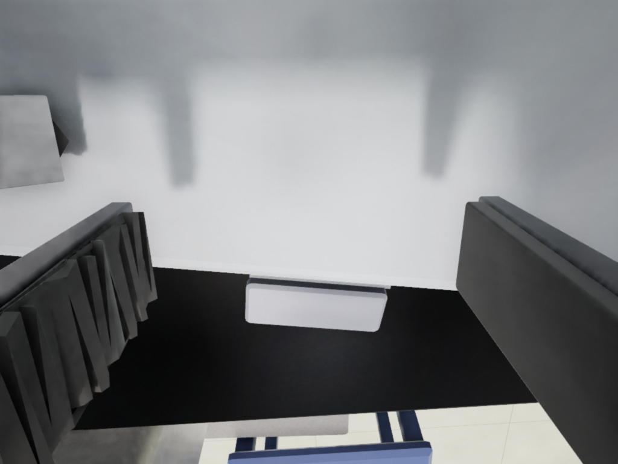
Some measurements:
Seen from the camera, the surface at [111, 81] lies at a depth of 112 millimeters.
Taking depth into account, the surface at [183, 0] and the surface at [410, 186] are 79 millimeters apart.
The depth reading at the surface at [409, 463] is 670 millimeters.
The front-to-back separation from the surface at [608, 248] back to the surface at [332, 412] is 122 millimeters.
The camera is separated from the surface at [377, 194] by 120 millimeters.
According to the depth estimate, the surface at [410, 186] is 120 millimeters from the camera.
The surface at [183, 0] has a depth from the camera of 109 millimeters.
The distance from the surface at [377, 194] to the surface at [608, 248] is 72 millimeters.
